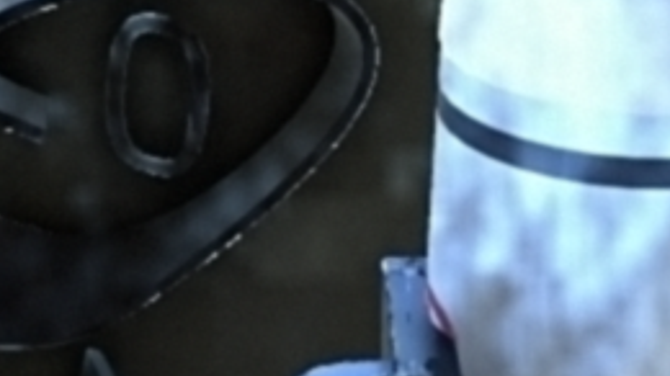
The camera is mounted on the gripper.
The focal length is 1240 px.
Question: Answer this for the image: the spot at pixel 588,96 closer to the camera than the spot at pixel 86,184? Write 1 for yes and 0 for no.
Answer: 1

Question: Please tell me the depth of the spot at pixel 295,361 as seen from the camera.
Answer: around 34.9 cm

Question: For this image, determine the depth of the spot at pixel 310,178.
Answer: around 33.5 cm

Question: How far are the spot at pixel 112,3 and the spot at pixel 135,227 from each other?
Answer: around 5.9 cm

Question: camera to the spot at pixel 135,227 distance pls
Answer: around 32.8 cm

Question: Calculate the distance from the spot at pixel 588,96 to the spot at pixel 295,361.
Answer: around 23.9 cm

